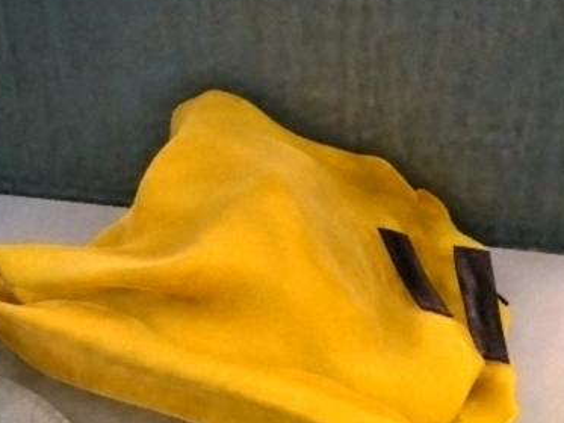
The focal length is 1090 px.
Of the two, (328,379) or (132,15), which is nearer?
(328,379)

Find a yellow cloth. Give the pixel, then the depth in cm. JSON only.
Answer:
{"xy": [227, 228], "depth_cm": 26.4}

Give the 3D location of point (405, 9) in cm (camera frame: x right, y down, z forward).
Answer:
(3.7, -6.0, 32.7)

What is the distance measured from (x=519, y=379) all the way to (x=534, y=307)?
3.7 cm

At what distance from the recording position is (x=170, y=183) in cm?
29.1

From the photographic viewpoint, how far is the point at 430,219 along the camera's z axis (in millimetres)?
352

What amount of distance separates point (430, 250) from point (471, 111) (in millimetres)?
45

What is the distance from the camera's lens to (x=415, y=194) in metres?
0.350

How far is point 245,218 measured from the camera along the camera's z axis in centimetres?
26.5

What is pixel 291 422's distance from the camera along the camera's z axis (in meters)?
0.238

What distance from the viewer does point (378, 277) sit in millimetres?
305

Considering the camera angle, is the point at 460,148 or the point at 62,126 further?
the point at 62,126

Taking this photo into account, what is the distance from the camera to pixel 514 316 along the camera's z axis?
322 mm

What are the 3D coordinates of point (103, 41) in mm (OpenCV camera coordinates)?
(-58, -56, 352)

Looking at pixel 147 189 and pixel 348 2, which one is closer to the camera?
pixel 147 189

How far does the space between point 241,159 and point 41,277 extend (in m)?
0.062

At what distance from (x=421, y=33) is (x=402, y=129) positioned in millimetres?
32

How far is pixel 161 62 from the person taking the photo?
35.1 centimetres
